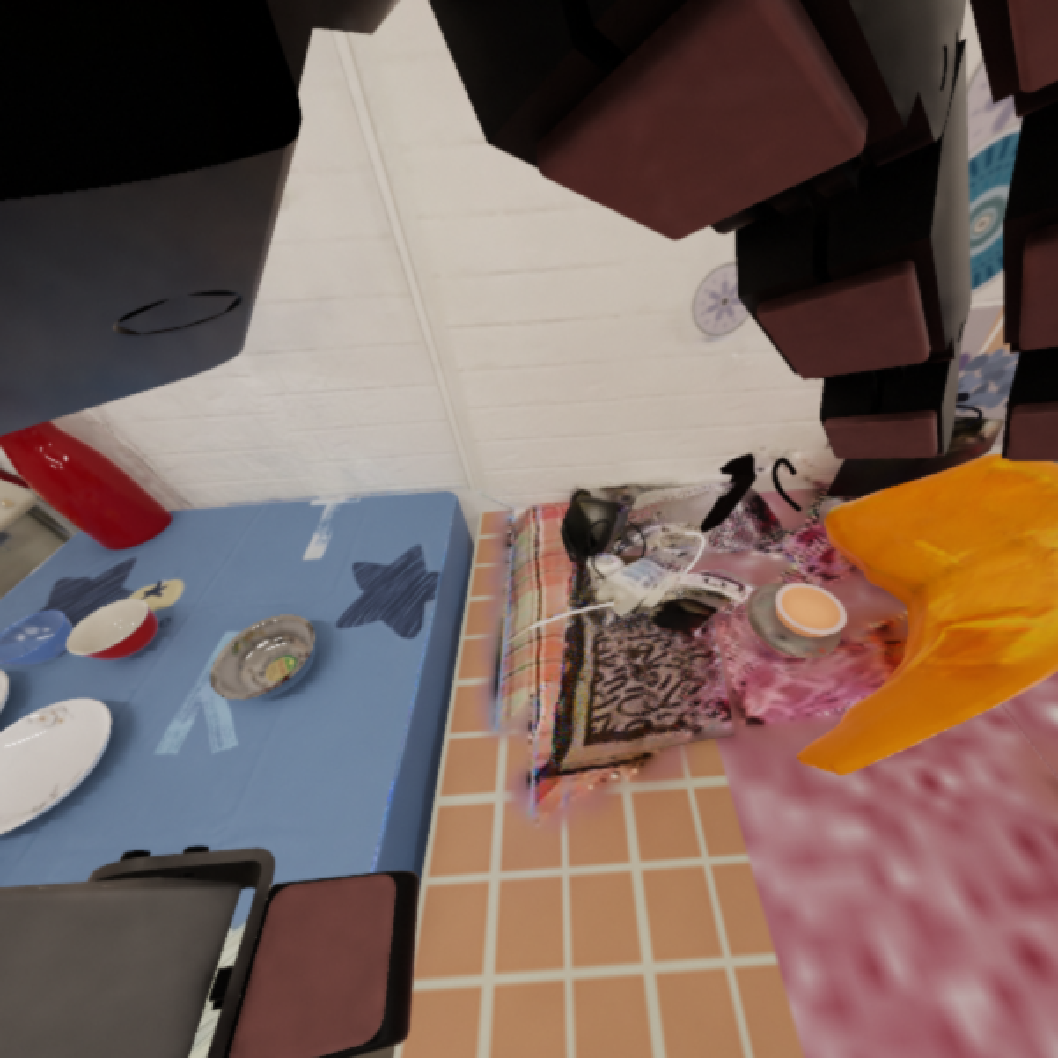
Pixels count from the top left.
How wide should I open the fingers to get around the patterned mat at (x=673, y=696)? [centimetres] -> 28.2 centimetres.
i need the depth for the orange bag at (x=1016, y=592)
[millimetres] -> 583 millimetres.
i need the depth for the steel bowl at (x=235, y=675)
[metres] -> 0.608 metres.
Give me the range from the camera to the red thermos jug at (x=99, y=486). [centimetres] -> 76.2 centimetres.
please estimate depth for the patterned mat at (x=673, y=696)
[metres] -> 0.653 metres.
